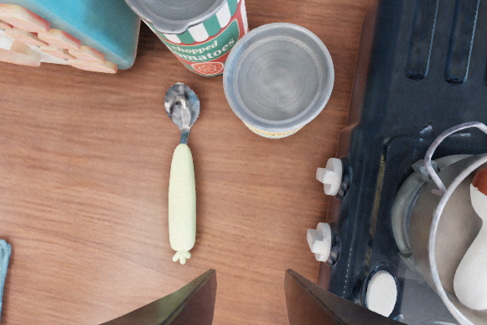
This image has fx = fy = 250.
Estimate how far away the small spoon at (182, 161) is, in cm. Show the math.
Real span ≈ 14.7 cm
Edges: (182, 83), (182, 264)
Span in the image = 264 − 83 = 181 px
Distance = focal length × real span / span in the image = 250 × 14.7 / 181 = 20.3 cm
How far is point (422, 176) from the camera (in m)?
0.15
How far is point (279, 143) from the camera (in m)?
0.21
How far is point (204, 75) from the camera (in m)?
0.21
